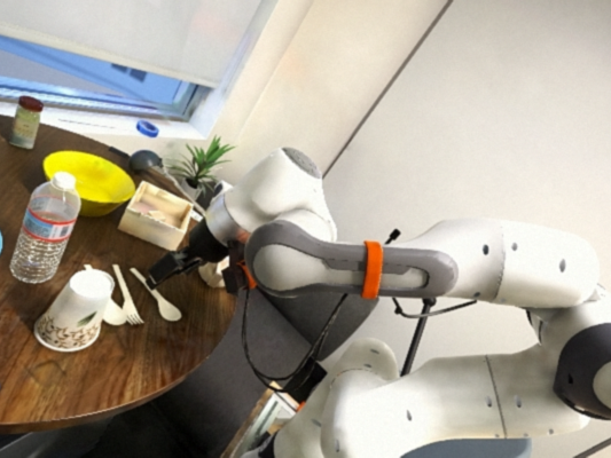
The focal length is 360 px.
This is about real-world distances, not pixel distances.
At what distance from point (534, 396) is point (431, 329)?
1.485 meters

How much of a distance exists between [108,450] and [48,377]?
113.2cm

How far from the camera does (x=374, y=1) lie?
1719 mm

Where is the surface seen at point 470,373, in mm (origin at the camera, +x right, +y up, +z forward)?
(229, -201, 512)

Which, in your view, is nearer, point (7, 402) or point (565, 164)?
point (7, 402)

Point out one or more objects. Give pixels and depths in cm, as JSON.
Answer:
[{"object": "jar", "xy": [23, 132], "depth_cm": 76.3}, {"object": "white patterned paper cup", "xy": [88, 303], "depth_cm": 47.9}, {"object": "potted plant", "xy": [213, 152], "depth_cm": 176.4}, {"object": "clear water bottle", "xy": [40, 255], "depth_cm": 53.1}, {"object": "light wooden box", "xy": [171, 242], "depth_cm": 79.8}]

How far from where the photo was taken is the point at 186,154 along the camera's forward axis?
1.898 metres

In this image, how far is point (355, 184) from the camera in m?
1.910

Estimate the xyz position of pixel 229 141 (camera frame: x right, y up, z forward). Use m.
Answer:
(-0.452, 0.524, 2.140)

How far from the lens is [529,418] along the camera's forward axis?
472 millimetres

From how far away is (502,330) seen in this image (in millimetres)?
1742

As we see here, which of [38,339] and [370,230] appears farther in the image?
[370,230]

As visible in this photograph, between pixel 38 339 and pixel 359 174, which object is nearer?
pixel 38 339

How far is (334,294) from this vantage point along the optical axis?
5.952 feet

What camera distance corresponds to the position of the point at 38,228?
1.652ft

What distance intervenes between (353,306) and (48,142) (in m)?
1.407

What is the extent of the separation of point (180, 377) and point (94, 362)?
0.134m

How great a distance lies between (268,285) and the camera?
449mm
